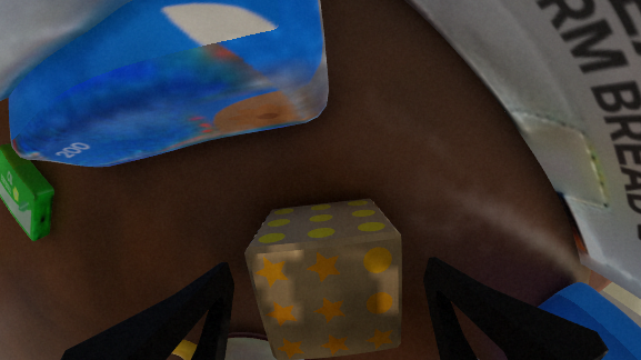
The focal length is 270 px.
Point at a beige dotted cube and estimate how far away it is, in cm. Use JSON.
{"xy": [301, 261], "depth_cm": 8.7}
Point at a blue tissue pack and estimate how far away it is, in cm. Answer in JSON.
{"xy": [273, 73], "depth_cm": 6.2}
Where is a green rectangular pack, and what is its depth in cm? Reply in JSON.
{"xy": [29, 200], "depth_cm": 10.5}
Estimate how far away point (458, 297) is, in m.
0.08
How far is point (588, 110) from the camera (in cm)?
7.9
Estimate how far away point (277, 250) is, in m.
0.09
